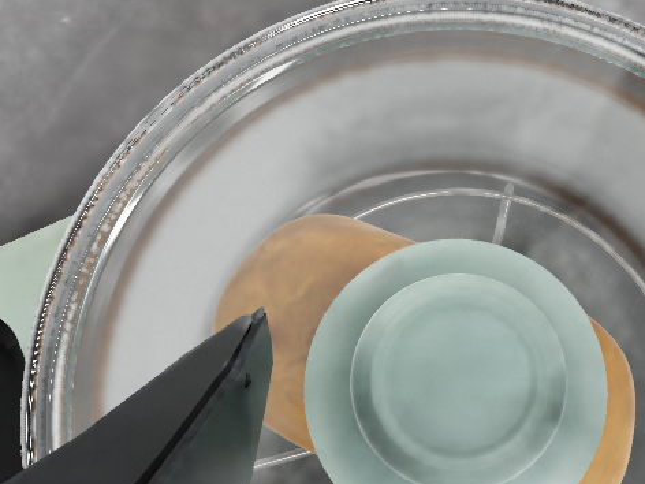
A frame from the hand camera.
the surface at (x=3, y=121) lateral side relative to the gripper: Left
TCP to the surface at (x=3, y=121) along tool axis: 198 mm
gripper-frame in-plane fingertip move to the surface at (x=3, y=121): Left 164 mm; down 45 mm
